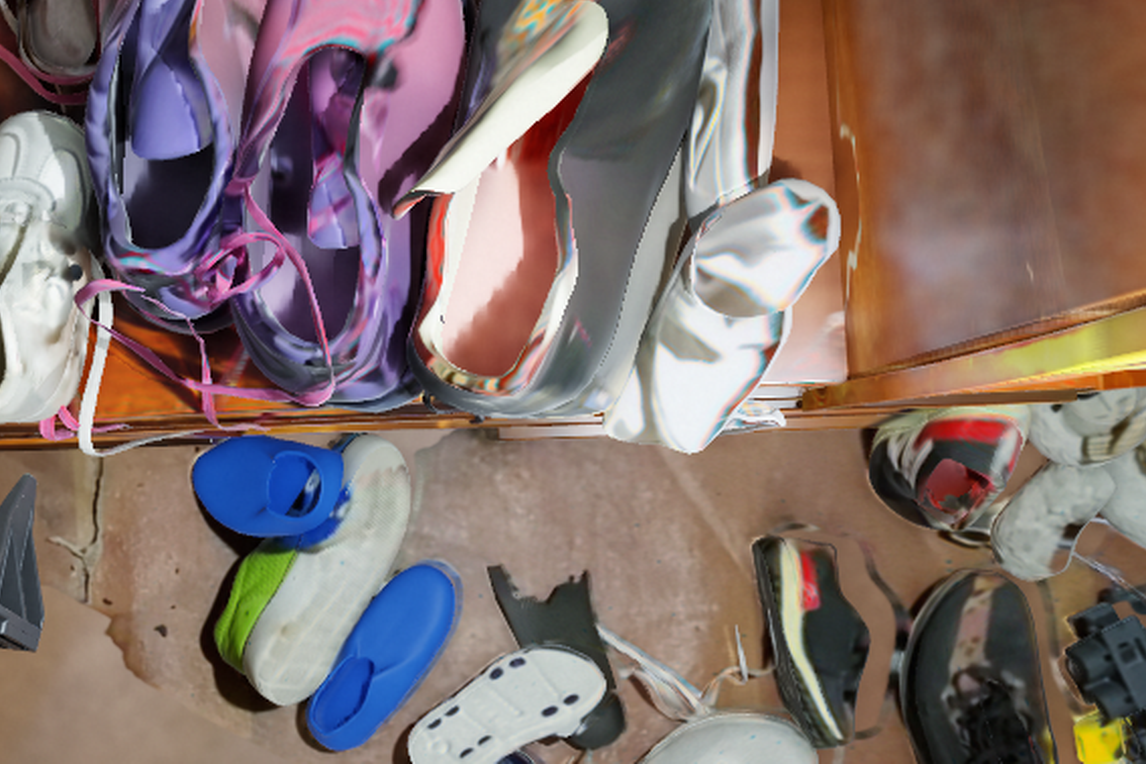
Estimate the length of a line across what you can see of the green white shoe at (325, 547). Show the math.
Actual span ≈ 26.0 cm
Edges: (248, 680), (388, 440)
Span in the image = √((388 - 248)² + (680 - 440)²) = 278 px
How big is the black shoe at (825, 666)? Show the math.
Actual span ≈ 19.2 cm
Edges: (797, 537), (842, 745)
Span in the image = √((842 - 797)² + (745 - 537)²) = 213 px
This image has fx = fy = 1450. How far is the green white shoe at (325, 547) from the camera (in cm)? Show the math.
Depth = focal length × actual span / span in the image = 1450 × 26.0 / 278 = 135.6 cm
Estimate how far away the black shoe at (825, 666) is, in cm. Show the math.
Depth = focal length × actual span / span in the image = 1450 × 19.2 / 213 = 130.7 cm
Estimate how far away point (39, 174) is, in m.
0.765
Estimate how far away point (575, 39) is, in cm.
74.8
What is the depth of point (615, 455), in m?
1.436
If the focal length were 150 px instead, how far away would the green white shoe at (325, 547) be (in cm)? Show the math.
Depth = focal length × actual span / span in the image = 150 × 26.0 / 278 = 14.0 cm
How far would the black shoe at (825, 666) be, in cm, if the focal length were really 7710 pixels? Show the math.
Depth = focal length × actual span / span in the image = 7710 × 19.2 / 213 = 695.0 cm
